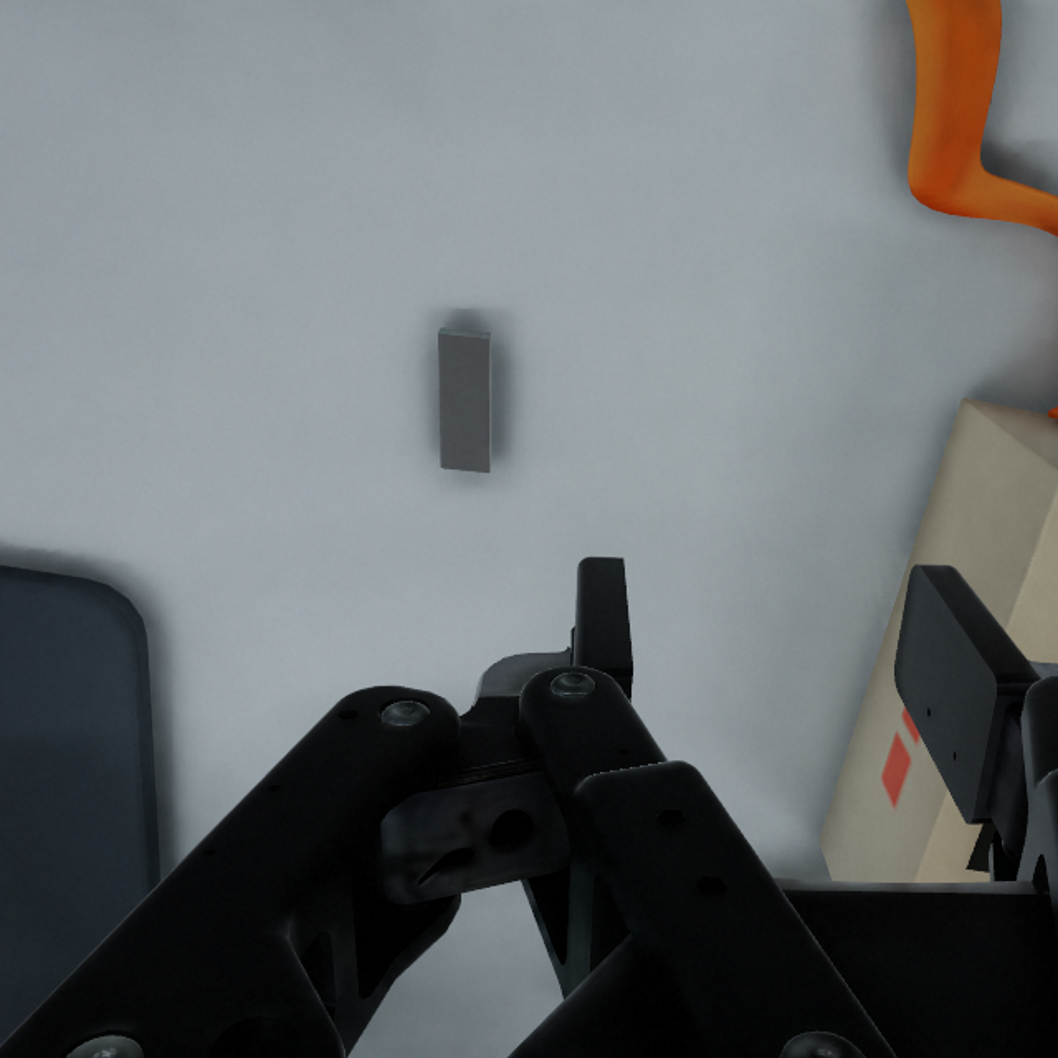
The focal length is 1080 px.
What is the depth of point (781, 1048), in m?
0.072
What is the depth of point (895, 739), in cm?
27.0
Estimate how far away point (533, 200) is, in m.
0.246
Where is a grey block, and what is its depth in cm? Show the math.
Location: (470, 420)
Opposite edges: (464, 330), (464, 471)
Span in the image = 471 − 330 = 141 px
True span ≈ 3.4 cm
Depth = focal length × true span / span in the image = 1080 × 3.4 / 141 = 26.0 cm
